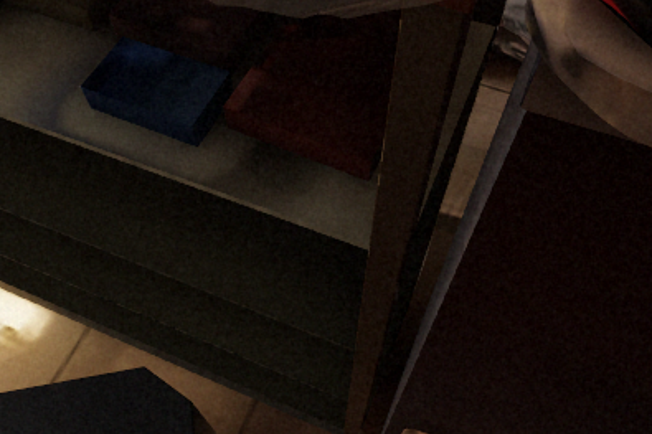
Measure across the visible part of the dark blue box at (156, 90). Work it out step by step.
Real size ≈ 6.3 cm
Endpoints: (143, 127), (170, 53)
Size in the image = √((170 - 143)² + (127 - 53)²) = 79 px
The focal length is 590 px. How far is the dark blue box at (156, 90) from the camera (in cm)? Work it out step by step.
Distance = focal length · real size / size in the image = 590 · 6.3 / 79 = 47.1 cm
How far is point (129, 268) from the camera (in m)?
0.889
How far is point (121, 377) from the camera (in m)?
0.826
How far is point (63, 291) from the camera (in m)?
1.083
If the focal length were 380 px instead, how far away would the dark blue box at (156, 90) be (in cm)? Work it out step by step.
Distance = focal length · real size / size in the image = 380 · 6.3 / 79 = 30.3 cm
